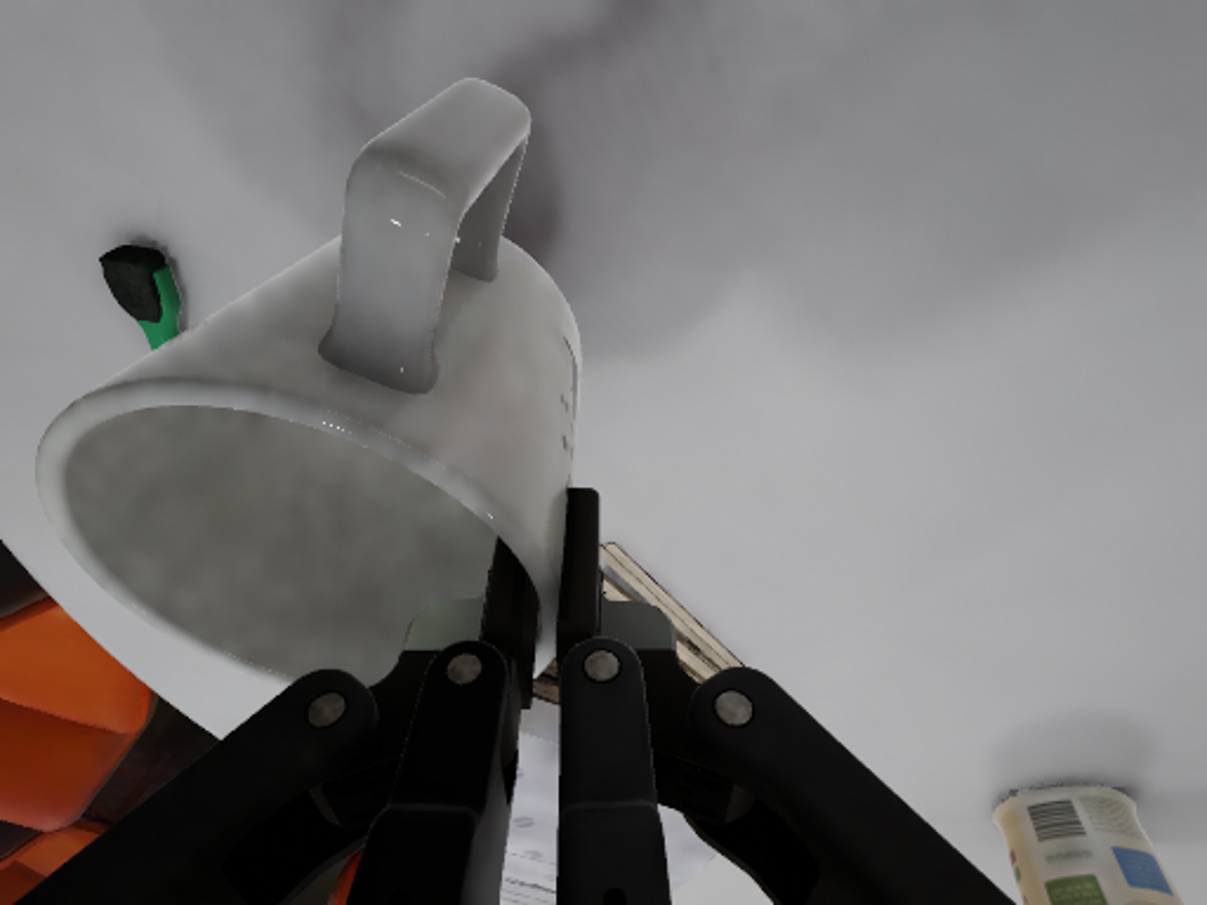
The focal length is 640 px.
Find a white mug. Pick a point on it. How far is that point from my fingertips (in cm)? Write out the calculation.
Where the fingertips would meet: at (555, 522), depth ≈ 13.5 cm
White mug: at (423, 399), depth ≈ 9.8 cm
Ahead = object depth − fingertip depth = 9.8 − 13.5 = -3.7 cm
Right of the fingertips ≈ -1.8 cm
Down from the fingertips ≈ -2.3 cm
Straight-line distance = √(ahead² + right² + down²) = √((-3.7)² + (-1.8)² + (-2.3)²) = 4.7 cm
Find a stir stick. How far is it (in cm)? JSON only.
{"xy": [694, 623], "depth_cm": 31.6}
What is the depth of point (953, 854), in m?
0.071
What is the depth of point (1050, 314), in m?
0.203
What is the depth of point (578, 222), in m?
0.202
